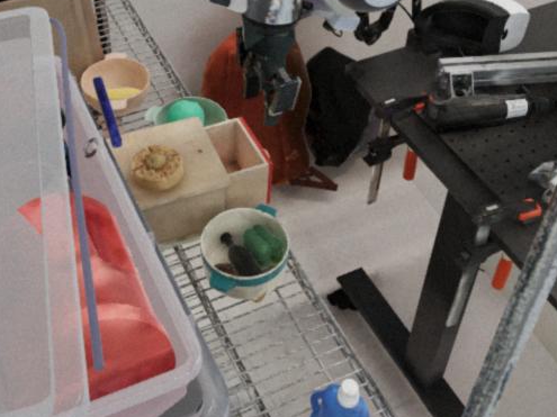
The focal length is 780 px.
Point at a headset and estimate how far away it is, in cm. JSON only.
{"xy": [500, 16], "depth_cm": 133.9}
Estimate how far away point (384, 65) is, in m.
1.417
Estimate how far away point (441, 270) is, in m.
1.466
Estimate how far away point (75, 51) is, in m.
1.354
